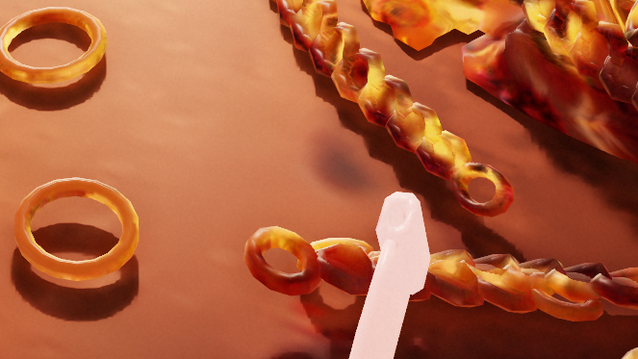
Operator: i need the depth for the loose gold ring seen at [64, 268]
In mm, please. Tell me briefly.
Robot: 485 mm from the camera.
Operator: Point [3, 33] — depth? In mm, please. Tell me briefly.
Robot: 543 mm from the camera.
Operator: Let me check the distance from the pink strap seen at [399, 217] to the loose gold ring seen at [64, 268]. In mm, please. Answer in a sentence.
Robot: They're about 77 mm apart.
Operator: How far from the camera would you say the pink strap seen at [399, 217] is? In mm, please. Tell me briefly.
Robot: Somewhere near 472 mm.
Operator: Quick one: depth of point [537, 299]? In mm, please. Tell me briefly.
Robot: 484 mm from the camera.
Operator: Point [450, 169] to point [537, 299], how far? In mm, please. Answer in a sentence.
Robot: My estimate is 45 mm.
